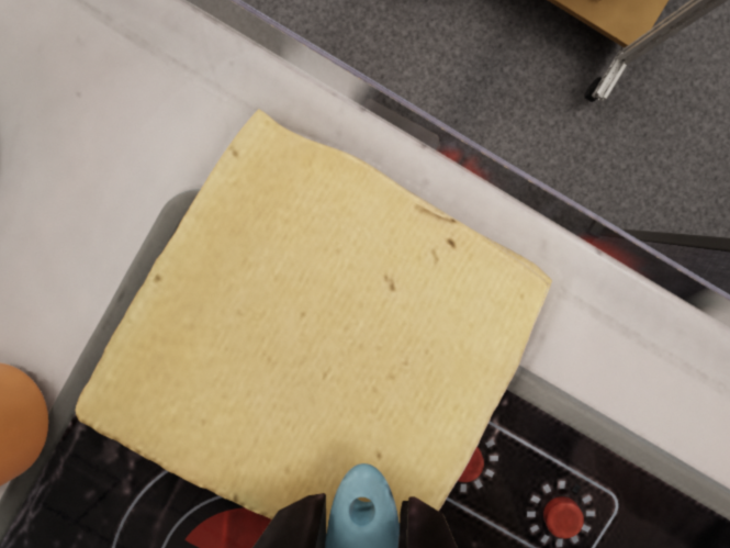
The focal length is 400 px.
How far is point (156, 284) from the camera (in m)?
0.110
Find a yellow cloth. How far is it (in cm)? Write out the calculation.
Location: (365, 299)
Edge pixels: (159, 257), (481, 435)
Size in pixels = sqrt((481 - 159)^2 + (435 - 257)^2) = 368 px
Real size ≈ 10.5 cm
Distance = focal length * real size / size in pixels = 400 * 10.5 / 368 = 11.4 cm
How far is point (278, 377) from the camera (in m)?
0.114
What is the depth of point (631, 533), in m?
0.131
